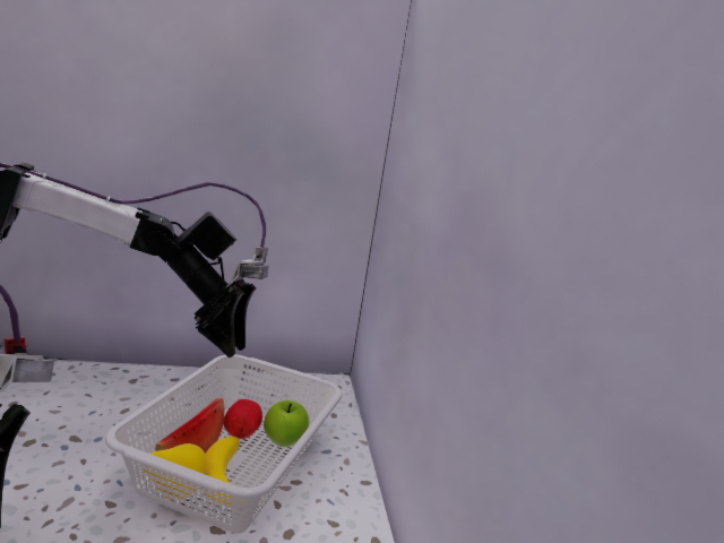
please estimate depth for the white plastic basket @ column 246, row 509
(Unit: inches) A rough figure will do.
Close to 28 in.
From the viewpoint of this shot, is the spot at pixel column 232, row 93 under 20 in away? Yes or no?
no
Which is farther from the spot the photo was taken from, the spot at pixel column 653, row 523 or the red apple @ column 235, row 423?
Looks like the red apple @ column 235, row 423.
From this vantage point, how far off is the green apple @ column 285, row 414? (Unit: inches) A rough figure will do.
I'd estimate 36 in.
Can you tell me whether the spot at pixel column 378, row 381 or the spot at pixel column 625, row 395 is closer to the camera?
The closer one is the spot at pixel column 625, row 395.
